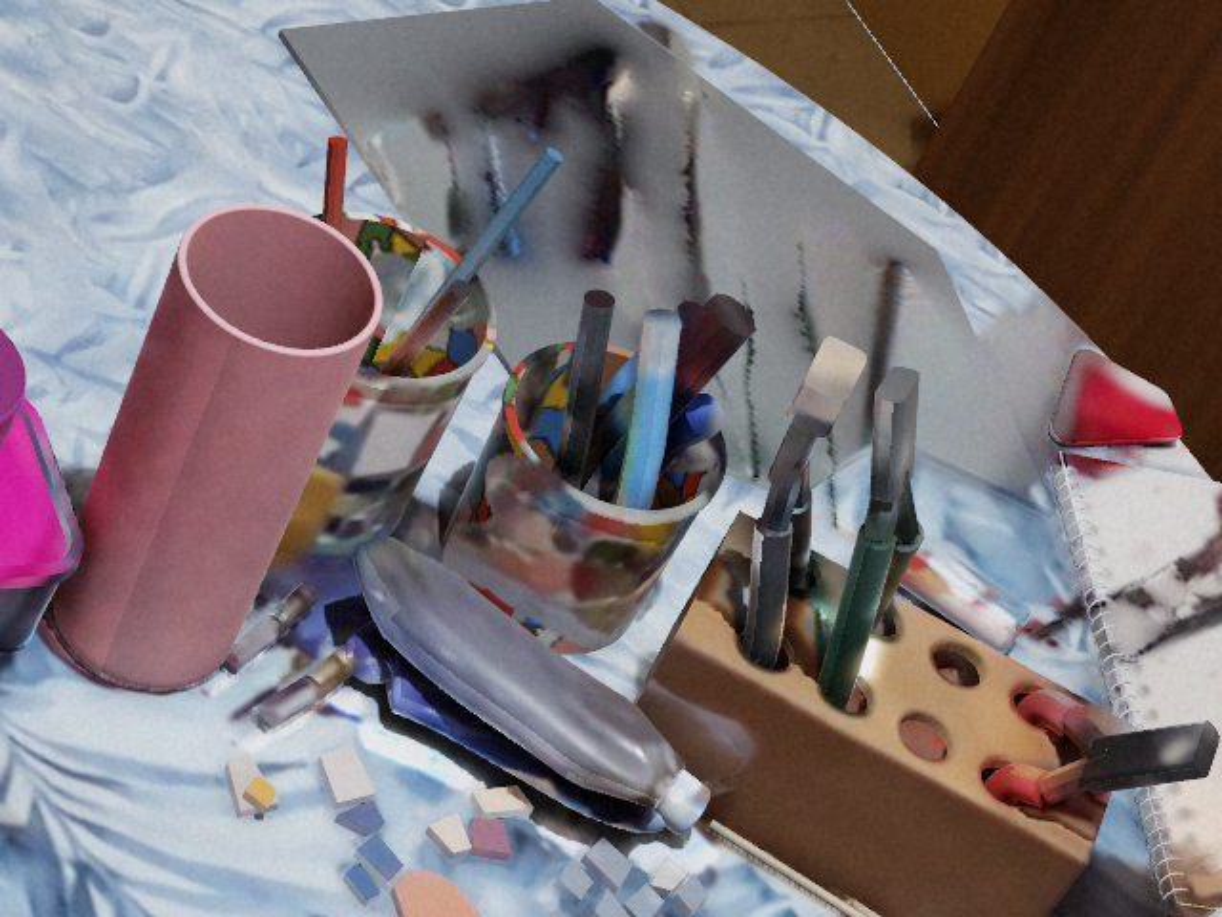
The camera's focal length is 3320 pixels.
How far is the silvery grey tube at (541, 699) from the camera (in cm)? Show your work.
Physical size ≈ 15.1 cm
Endpoints: (353, 561), (667, 792)
Size in pixels = √((667 − 353)² + (792 − 561)²) = 390 px
Distance = focal length × physical size ÷ size in pixels = 3320 × 15.1 ÷ 390 = 128.5 cm
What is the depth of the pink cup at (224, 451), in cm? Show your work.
Physical size ≈ 7.2 cm
Endpoints: (118, 412), (307, 483)
Size in pixels = √((307 − 118)² + (483 − 412)²) = 202 px
Distance = focal length × physical size ÷ size in pixels = 3320 × 7.2 ÷ 202 = 118.3 cm
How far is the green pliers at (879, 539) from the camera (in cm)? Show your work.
Physical size ≈ 2.4 cm
Endpoints: (857, 535), (920, 547)
Size in pixels = √((920 − 857)² + (547 − 535)²) = 64 px
Distance = focal length × physical size ÷ size in pixels = 3320 × 2.4 ÷ 64 = 124.5 cm
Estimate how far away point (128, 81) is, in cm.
149.1
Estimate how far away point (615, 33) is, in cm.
164.1
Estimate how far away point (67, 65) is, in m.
1.484
